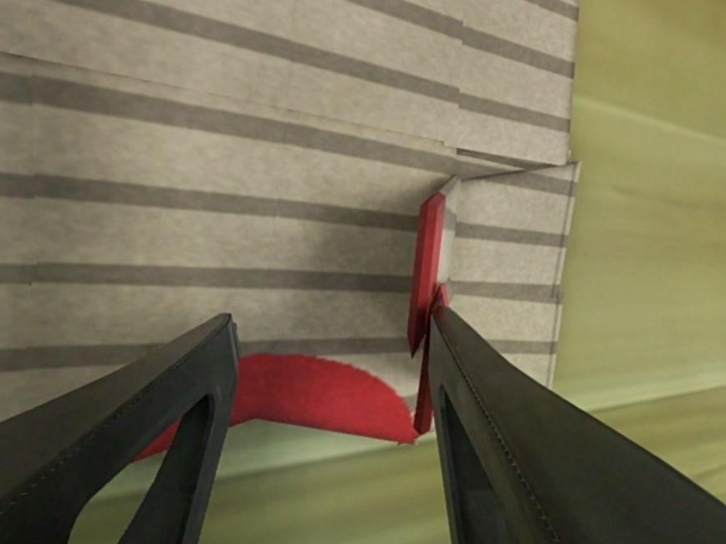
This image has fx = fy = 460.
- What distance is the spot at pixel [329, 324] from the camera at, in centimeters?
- Around 18.1 cm
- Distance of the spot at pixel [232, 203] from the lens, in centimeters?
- Around 15.7 cm
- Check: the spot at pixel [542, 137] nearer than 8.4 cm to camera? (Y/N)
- N
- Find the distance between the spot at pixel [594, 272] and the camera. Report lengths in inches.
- Around 10.1 in
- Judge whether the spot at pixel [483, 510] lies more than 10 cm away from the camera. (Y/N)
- N
